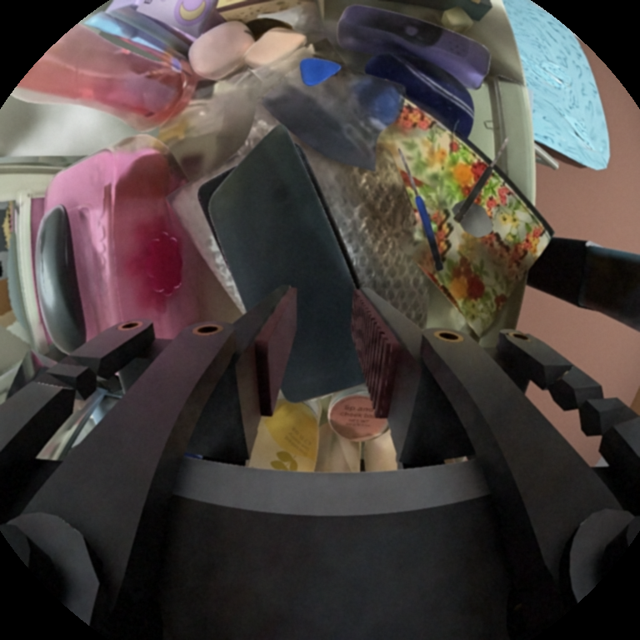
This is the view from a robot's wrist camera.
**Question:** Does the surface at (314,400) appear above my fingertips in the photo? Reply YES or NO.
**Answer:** NO.

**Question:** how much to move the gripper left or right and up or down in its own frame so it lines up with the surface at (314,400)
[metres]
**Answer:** Go 0.007 m to the left and 0.081 m down.

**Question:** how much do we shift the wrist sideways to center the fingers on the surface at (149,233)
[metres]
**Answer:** Should be 0.117 m to the left.

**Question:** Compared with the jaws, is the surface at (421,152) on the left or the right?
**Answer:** Should be right.

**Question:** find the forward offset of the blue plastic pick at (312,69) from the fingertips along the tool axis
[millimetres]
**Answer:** 29 mm.

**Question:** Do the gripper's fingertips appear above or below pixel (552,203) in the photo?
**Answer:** The gripper's fingertips appear below pixel (552,203) in the photo.

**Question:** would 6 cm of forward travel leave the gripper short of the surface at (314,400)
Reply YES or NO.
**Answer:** NO.

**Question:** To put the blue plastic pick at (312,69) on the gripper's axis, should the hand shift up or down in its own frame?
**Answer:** The gripper should go up.

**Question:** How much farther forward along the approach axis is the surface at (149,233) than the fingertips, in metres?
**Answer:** 0.035 m.

